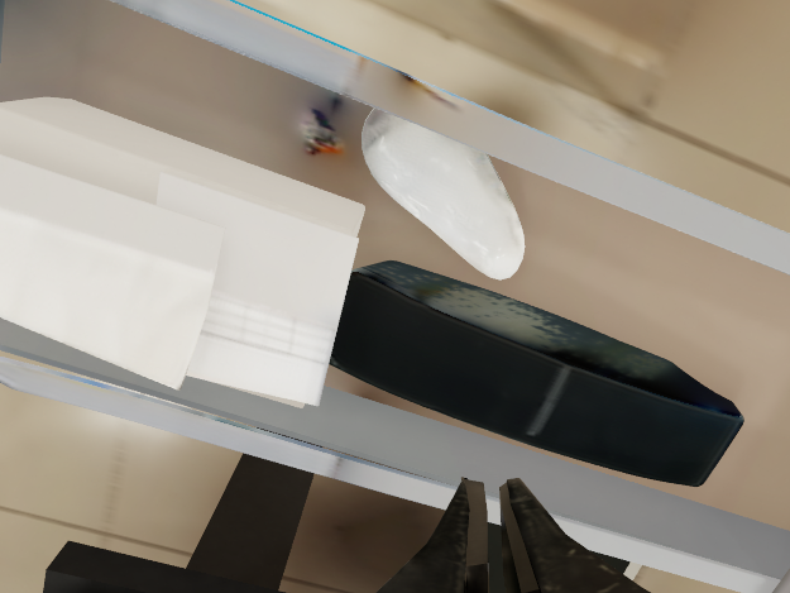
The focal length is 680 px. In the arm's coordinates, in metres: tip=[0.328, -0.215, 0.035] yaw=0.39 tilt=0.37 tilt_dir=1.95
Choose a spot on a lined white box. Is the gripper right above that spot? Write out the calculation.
Lined white box: at (255, 295)
Where the gripper would land: (472, 312)
Offset right in the picture ≈ -0.064 m
Offset up in the picture ≈ 0.016 m
Picture right, in the arm's axes = (cos(yaw), sin(yaw)) = (cos(0.39), sin(0.39)) = (0.925, 0.380)
Picture up, in the arm's axes = (-sin(yaw), cos(yaw)) = (-0.380, 0.925)
Move = offset right × picture right + offset up × picture up = -0.064 × (0.925, 0.380) + 0.016 × (-0.380, 0.925) = (-0.065, -0.010) m
Target = tip + move = (0.328, -0.215) + (-0.065, -0.010) = (0.263, -0.225) m
Length of the move = √((-0.065)² + (-0.010)²) = 0.066 m
Lined up (within 0.02 m)? 0.066 ≥ 0.02, so no
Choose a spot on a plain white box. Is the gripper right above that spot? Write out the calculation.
Plain white box: at (109, 280)
Where the gripper would land: (472, 312)
Offset right in the picture ≈ -0.100 m
Offset up in the picture ≈ 0.024 m
Picture right, in the arm's axes = (cos(yaw), sin(yaw)) = (cos(0.39), sin(0.39)) = (0.925, 0.380)
Picture up, in the arm's axes = (-sin(yaw), cos(yaw)) = (-0.380, 0.925)
Move = offset right × picture right + offset up × picture up = -0.100 × (0.925, 0.380) + 0.024 × (-0.380, 0.925) = (-0.102, -0.016) m
Target = tip + move = (0.328, -0.215) + (-0.102, -0.016) = (0.226, -0.231) m
Length of the move = √((-0.102)² + (-0.016)²) = 0.103 m
Lined up (within 0.02 m)? 0.103 ≥ 0.02, so no
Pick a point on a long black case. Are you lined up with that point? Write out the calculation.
Long black case: at (539, 397)
Where the gripper would land: (472, 312)
Offset right in the picture ≈ 0.021 m
Offset up in the picture ≈ -0.030 m
Picture right, in the arm's axes = (cos(yaw), sin(yaw)) = (cos(0.39), sin(0.39)) = (0.925, 0.380)
Picture up, in the arm's axes = (-sin(yaw), cos(yaw)) = (-0.380, 0.925)
Move = offset right × picture right + offset up × picture up = 0.021 × (0.925, 0.380) + (-0.030) × (-0.380, 0.925) = (0.031, -0.020) m
Target = tip + move = (0.328, -0.215) + (0.031, -0.020) = (0.359, -0.235) m
Length of the move = √(0.031² + (-0.020)²) = 0.037 m
Lined up (within 0.02 m)? 0.037 ≥ 0.02, so no
